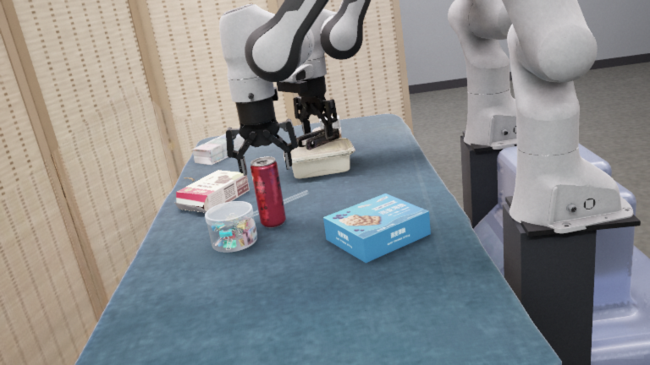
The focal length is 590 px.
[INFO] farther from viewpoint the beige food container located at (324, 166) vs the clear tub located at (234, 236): The beige food container
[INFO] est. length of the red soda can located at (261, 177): 0.5 ft
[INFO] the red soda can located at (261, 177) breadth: 0.2 ft
